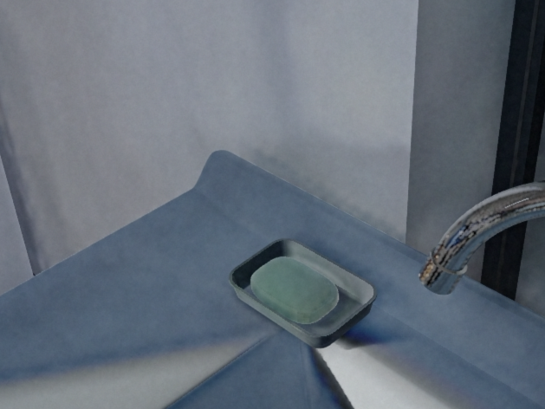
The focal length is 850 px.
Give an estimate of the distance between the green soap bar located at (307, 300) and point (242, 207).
About 7.1 inches.
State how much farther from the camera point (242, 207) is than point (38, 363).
About 6.1 inches.
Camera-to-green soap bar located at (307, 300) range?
About 30.7 inches.
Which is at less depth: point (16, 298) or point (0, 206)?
Point (16, 298).
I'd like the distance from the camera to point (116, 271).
About 33.9 inches.
